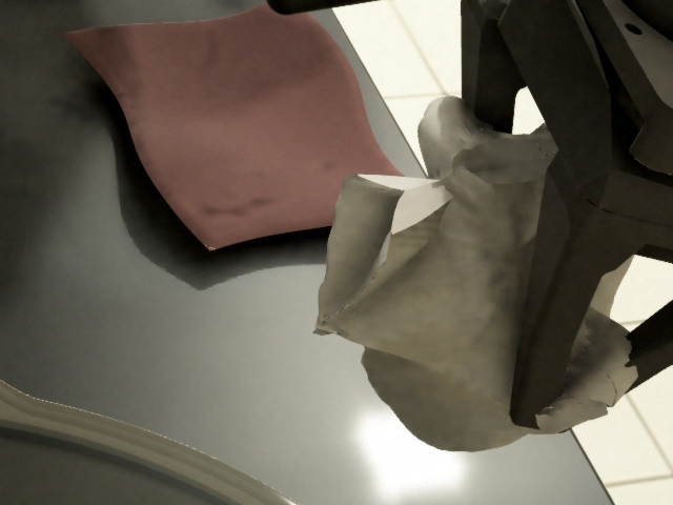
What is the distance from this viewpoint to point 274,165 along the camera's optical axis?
604 millimetres

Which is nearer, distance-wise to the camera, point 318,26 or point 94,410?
point 94,410

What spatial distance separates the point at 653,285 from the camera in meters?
1.97

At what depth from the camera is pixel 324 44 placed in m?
0.65

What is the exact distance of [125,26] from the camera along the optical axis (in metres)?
0.65

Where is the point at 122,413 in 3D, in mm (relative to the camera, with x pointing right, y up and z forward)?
(-57, -43, 519)

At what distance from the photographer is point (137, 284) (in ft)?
1.84

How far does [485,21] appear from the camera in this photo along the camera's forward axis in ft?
1.44

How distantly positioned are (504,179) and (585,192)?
0.05m

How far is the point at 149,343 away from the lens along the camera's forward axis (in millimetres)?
542

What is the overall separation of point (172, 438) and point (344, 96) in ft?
0.54

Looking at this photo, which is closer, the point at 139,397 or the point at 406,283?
the point at 406,283

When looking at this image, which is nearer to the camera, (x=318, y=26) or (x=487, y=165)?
(x=487, y=165)

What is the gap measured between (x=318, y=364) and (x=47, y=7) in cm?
19.4

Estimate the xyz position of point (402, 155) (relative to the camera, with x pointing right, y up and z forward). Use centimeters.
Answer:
(2.1, 3.1, 62.8)

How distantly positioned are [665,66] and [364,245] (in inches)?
3.40

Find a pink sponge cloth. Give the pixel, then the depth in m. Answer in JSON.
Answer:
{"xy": [271, 116], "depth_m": 0.628}

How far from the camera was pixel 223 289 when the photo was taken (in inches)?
22.22
